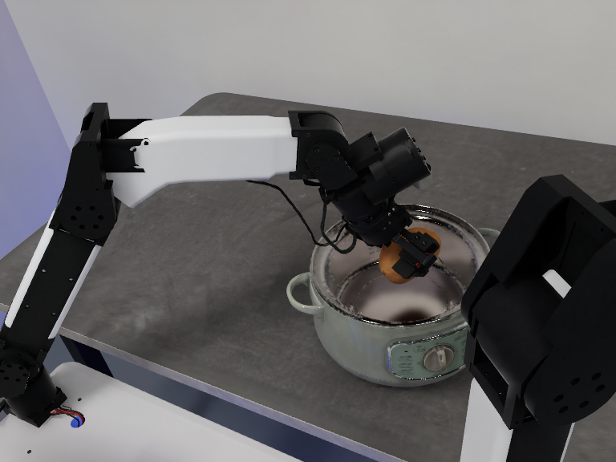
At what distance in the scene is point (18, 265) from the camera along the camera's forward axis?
1115 mm

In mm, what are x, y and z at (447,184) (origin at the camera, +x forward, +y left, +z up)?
(1141, -261, 88)

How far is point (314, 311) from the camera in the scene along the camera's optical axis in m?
0.78

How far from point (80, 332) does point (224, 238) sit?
289mm

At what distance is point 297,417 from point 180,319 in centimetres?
26.9

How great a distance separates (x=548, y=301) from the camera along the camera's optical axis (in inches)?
13.85

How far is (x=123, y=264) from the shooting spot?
1.08m

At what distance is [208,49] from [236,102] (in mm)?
145

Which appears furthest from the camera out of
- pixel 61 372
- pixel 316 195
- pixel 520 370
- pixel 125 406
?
pixel 316 195

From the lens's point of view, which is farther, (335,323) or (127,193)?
(335,323)

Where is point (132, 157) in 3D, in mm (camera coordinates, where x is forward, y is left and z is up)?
(610, 176, 74)

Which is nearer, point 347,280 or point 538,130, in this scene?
point 347,280

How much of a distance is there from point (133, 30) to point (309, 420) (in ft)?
3.90

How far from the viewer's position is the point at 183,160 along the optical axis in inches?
24.49

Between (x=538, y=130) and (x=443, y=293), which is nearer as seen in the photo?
(x=443, y=293)

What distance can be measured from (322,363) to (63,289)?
14.17 inches

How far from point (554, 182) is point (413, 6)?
94.1 centimetres

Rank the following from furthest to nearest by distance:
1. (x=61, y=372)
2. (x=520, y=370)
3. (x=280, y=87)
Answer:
1. (x=280, y=87)
2. (x=61, y=372)
3. (x=520, y=370)

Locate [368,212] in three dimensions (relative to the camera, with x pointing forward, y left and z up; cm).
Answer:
(68.8, -6.8, 2.1)

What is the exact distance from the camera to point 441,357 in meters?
0.72

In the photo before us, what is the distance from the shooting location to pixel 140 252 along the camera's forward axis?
1099 mm

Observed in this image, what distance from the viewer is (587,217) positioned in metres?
0.33

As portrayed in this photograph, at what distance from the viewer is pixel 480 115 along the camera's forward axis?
1270 millimetres
